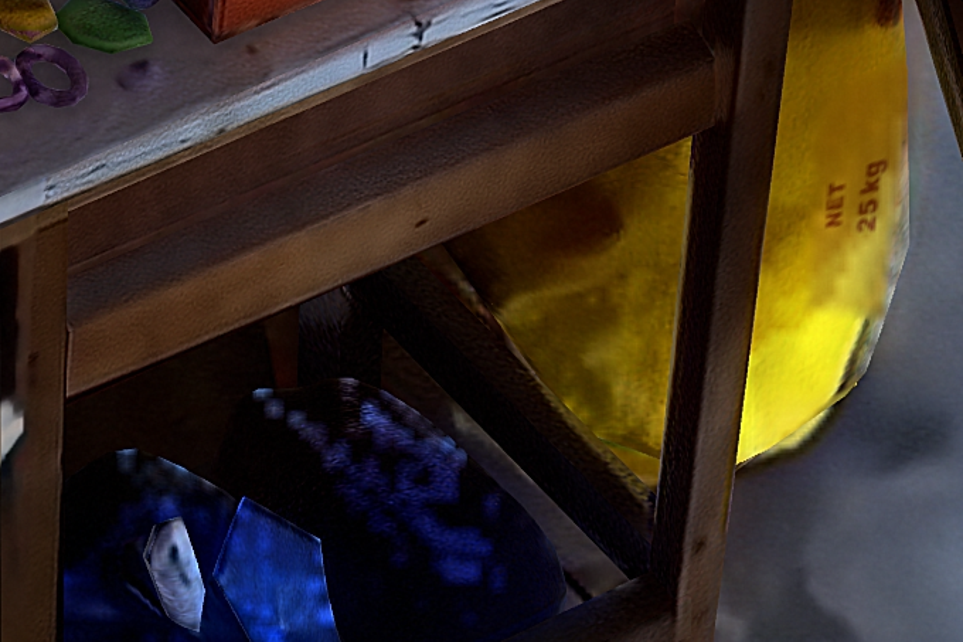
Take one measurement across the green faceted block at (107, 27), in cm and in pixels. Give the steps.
Physical span ≈ 4.1 cm
Edges: (61, 8), (145, 43)
Apparent span = sqrt((145 - 61)^2 + (43 - 8)^2) = 91 px
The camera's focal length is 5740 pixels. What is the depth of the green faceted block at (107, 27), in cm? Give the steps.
Distance = focal length * physical span / apparent span = 5740 * 4.1 / 91 = 258.6 cm
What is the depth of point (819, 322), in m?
3.33
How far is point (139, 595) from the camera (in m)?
2.85
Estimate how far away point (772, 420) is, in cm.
333.5
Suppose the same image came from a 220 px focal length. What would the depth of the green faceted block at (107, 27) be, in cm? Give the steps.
Distance = focal length * physical span / apparent span = 220 * 4.1 / 91 = 9.9 cm
